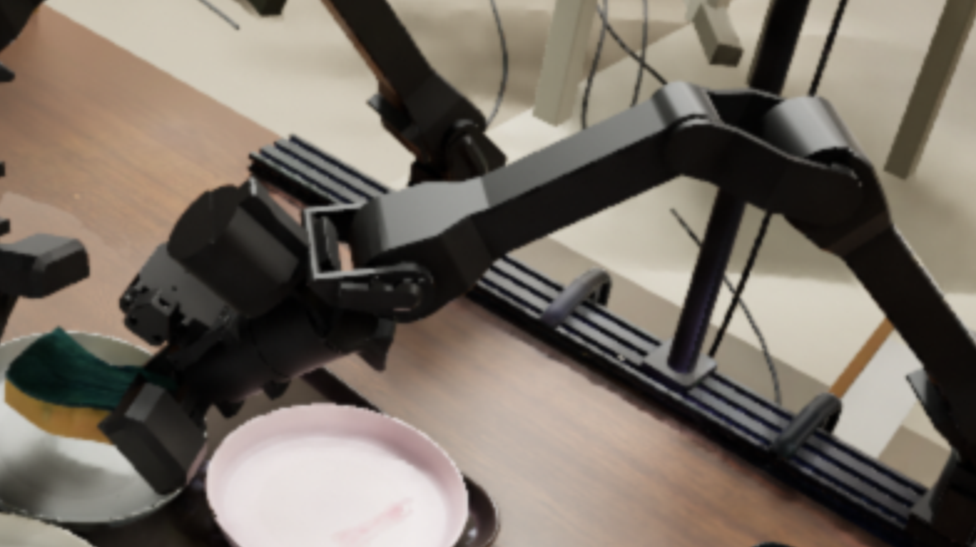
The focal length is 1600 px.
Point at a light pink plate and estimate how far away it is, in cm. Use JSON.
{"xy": [312, 466], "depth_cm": 116.5}
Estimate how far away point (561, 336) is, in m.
1.309
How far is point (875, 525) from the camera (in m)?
1.185
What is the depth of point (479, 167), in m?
1.309
